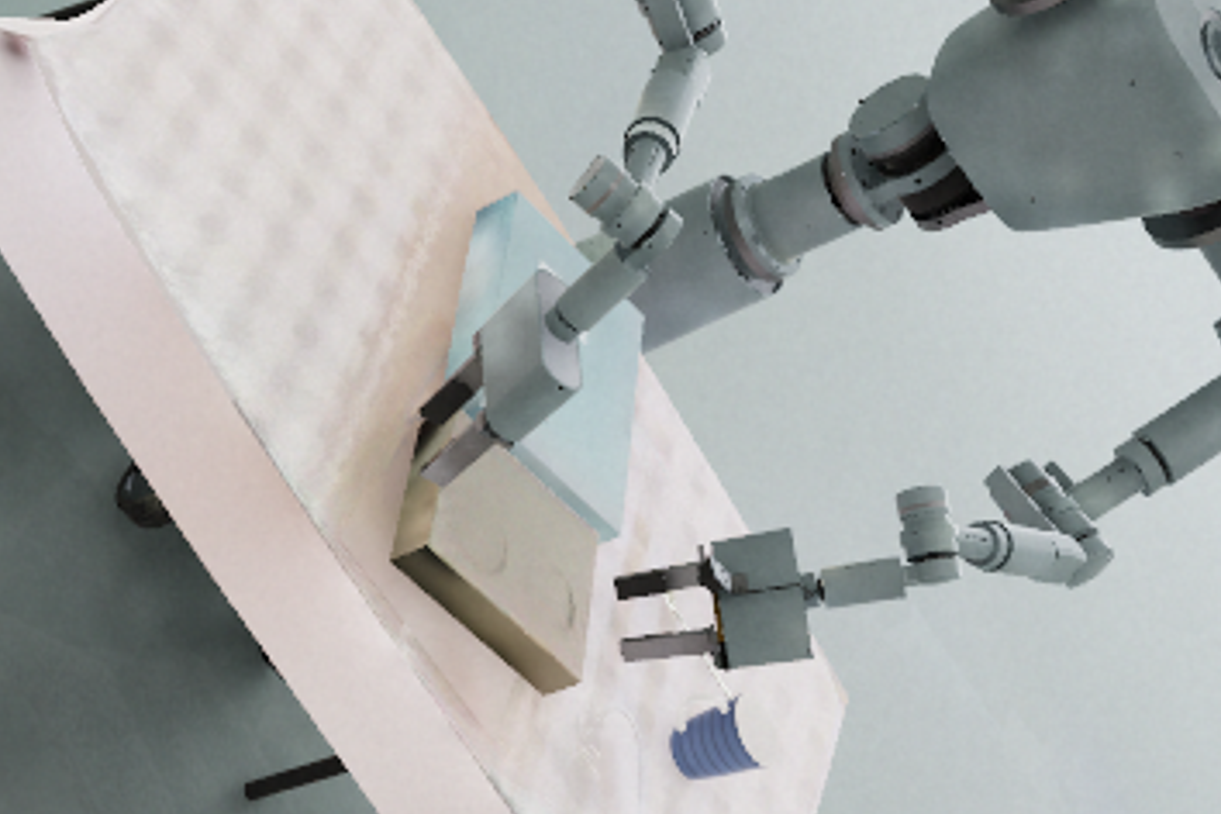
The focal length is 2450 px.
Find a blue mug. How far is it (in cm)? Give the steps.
Location: (739, 746)
Opposite edges: (669, 736), (776, 736)
Apparent span = 776 − 669 = 107 px
Real span ≈ 11.3 cm
Depth = focal length × real span ÷ apparent span = 2450 × 11.3 ÷ 107 = 258.7 cm
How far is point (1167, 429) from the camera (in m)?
2.72
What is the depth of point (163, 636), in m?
3.20
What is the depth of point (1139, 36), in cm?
253.1
